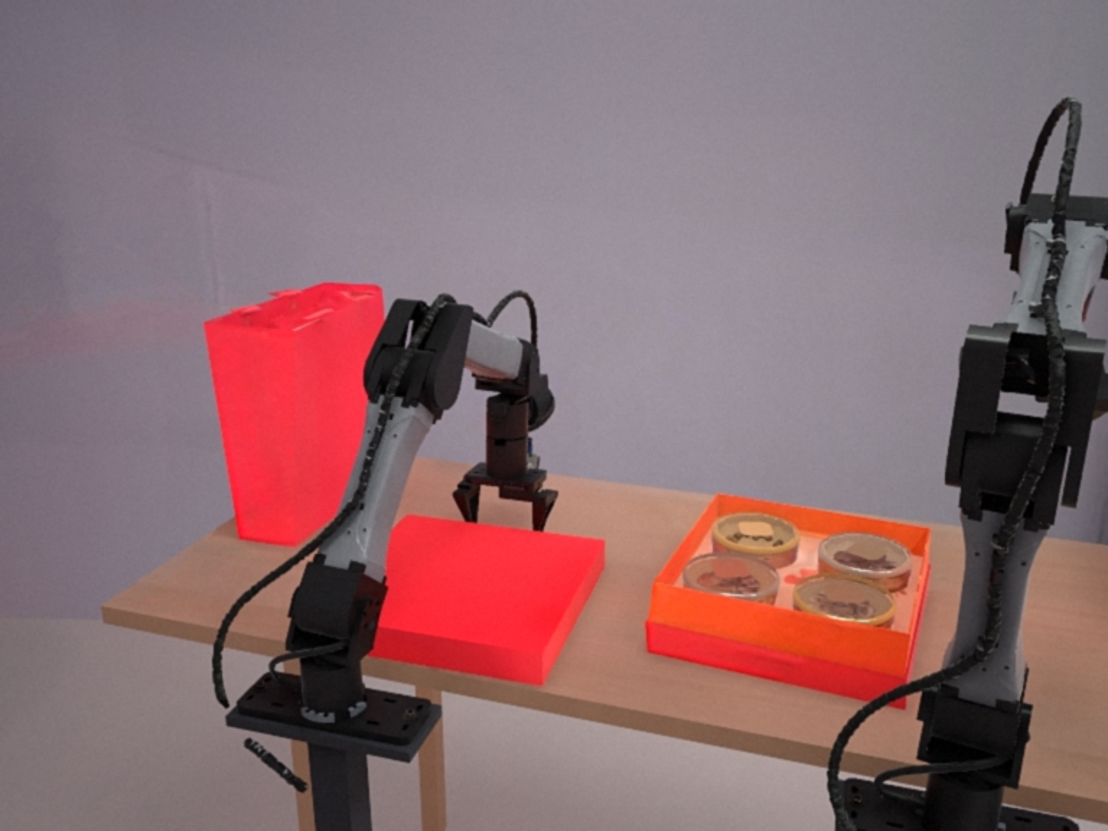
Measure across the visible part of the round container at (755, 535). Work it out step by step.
True span ≈ 11.3 cm
Opposite edges: (711, 535), (800, 535)
Span in pixels = 800 − 711 = 89 px
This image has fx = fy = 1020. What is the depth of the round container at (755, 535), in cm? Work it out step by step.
Distance = focal length × true span / span in pixels = 1020 × 11.3 / 89 = 129.5 cm
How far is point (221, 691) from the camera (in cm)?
103.8
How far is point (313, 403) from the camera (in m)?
1.441
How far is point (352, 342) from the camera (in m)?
1.534
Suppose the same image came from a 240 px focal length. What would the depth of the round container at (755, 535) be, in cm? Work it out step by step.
Distance = focal length × true span / span in pixels = 240 × 11.3 / 89 = 30.5 cm
